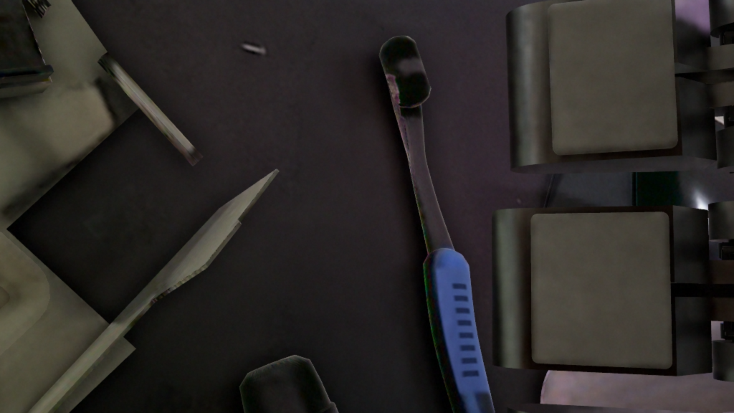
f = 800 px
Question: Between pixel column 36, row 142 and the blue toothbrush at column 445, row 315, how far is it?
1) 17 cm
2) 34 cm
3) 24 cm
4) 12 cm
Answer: 4

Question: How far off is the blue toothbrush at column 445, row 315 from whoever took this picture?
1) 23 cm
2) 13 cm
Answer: 1

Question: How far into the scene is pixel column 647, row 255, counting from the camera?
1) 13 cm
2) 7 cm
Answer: 1

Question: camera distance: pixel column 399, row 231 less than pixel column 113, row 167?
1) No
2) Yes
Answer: 1

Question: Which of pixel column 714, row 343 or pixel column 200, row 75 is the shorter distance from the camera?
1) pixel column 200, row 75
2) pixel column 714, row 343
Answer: 2

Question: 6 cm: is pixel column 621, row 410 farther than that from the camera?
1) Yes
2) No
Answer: 1

